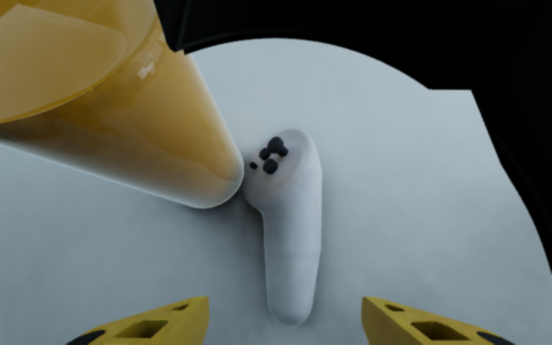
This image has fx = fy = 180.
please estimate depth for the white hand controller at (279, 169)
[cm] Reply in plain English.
Close to 12.3 cm.
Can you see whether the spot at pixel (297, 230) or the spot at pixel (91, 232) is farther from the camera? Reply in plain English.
My answer is the spot at pixel (91, 232).
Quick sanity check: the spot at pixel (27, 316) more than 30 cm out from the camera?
No.
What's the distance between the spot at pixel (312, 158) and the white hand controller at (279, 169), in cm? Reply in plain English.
Around 2.4 cm, point to point.
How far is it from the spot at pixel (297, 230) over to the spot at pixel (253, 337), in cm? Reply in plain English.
8.6 cm
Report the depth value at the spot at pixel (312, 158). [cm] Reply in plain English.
Close to 11.3 cm.
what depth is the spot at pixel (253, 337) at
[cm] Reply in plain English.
About 12.5 cm from the camera.
